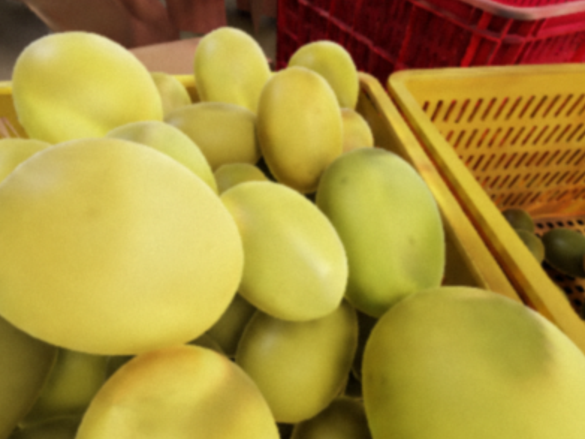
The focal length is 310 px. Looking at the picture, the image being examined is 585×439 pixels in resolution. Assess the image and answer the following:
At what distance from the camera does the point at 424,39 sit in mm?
424

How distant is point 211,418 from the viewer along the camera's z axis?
3.03 inches

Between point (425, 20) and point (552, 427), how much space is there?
1.536ft

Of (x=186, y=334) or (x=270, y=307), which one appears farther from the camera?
(x=270, y=307)

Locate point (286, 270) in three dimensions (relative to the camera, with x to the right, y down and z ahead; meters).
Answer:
(-0.003, 0.020, 0.119)

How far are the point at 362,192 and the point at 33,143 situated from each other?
0.469ft

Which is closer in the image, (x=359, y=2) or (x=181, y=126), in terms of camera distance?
(x=181, y=126)

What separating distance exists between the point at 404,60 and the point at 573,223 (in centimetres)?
39.9

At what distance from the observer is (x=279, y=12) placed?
75.0 centimetres

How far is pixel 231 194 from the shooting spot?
140 mm

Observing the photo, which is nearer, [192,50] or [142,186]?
[142,186]

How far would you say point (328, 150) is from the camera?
0.193m

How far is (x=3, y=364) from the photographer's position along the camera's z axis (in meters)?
0.098

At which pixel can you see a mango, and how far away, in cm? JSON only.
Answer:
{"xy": [93, 256], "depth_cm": 7.1}

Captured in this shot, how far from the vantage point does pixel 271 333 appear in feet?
0.476

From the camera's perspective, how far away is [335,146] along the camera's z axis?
19.7 cm

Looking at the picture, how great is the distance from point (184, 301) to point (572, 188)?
626mm

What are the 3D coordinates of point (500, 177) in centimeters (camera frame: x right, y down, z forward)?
(29.7, -5.9, 45.6)
